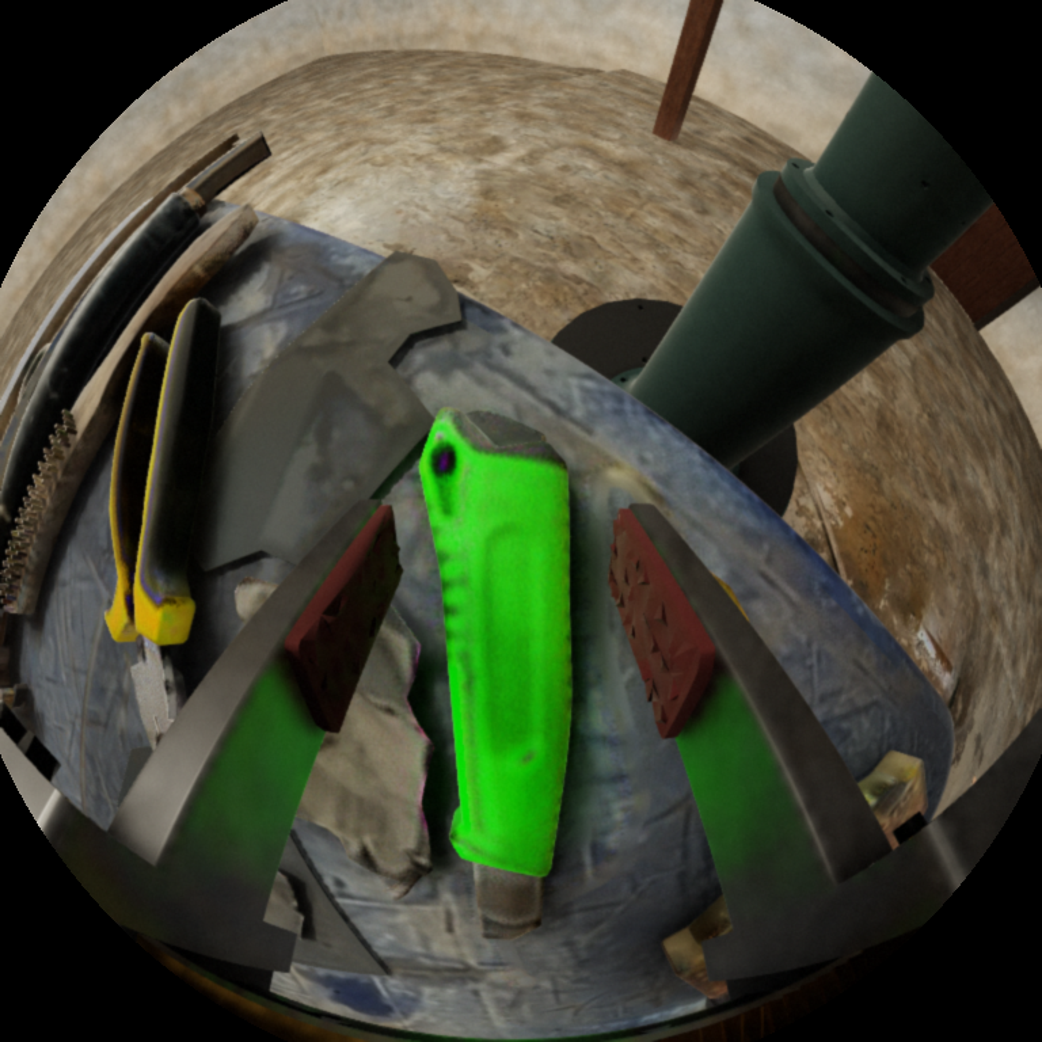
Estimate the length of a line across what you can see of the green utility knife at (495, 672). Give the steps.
Real size ≈ 2.7 cm
Endpoints: (449, 674), (571, 670)
Size in the image = √((571 - 449)² + (674 - 670)²) = 122 px
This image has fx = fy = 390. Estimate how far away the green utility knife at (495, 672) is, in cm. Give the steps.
Depth = focal length × real size / size in the image = 390 × 2.7 / 122 = 8.6 cm
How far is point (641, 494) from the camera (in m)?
0.108
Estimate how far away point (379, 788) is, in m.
0.085
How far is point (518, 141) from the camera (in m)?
1.097
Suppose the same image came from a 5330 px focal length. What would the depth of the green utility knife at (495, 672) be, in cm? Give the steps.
Depth = focal length × real size / size in the image = 5330 × 2.7 / 122 = 118.0 cm
